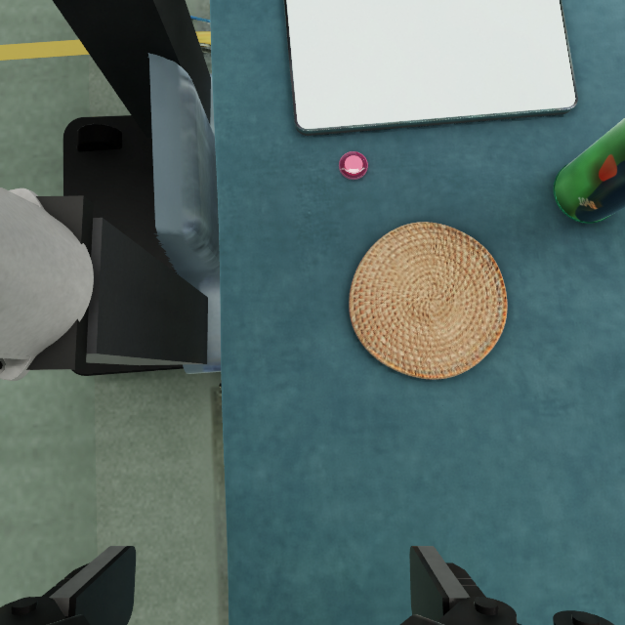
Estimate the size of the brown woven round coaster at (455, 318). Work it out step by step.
Physical size ≈ 15.5 cm
Edges: (358, 266), (499, 336)
Apparent size = sqrt((499 - 358)^2 + (336 - 266)^2) = 157 px
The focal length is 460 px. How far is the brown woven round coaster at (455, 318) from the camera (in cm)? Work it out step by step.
Depth = focal length * physical size / apparent size = 460 * 15.5 / 157 = 45.4 cm
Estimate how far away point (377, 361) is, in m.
0.46
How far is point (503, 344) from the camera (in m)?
0.46
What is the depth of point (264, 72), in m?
0.50
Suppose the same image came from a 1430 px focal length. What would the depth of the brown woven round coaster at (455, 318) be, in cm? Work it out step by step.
Depth = focal length * physical size / apparent size = 1430 * 15.5 / 157 = 141.2 cm
